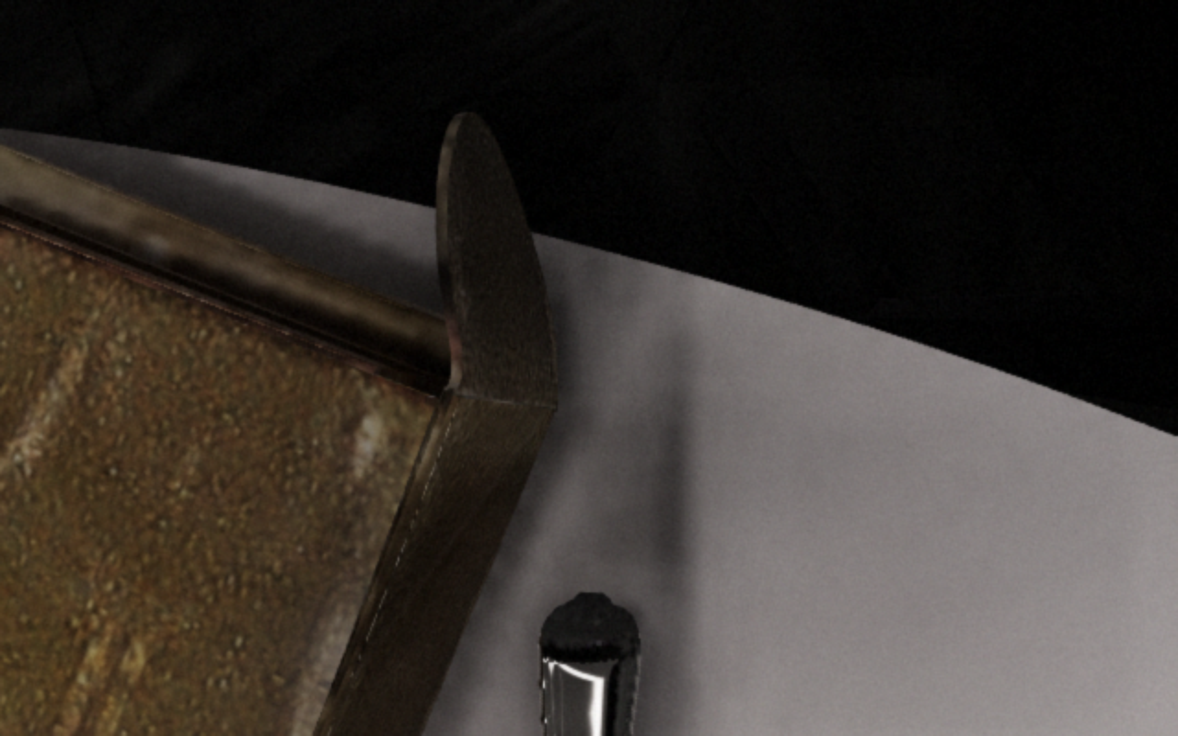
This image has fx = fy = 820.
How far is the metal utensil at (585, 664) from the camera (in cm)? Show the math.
Real span ~ 2.0 cm
Edge pixels: (537, 664), (640, 664)
Apparent span = 640 - 537 = 103 px
Distance = focal length * real span / apparent span = 820 * 2.0 / 103 = 15.9 cm
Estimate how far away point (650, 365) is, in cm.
16.1
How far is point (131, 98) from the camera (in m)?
0.905
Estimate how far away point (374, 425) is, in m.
0.094
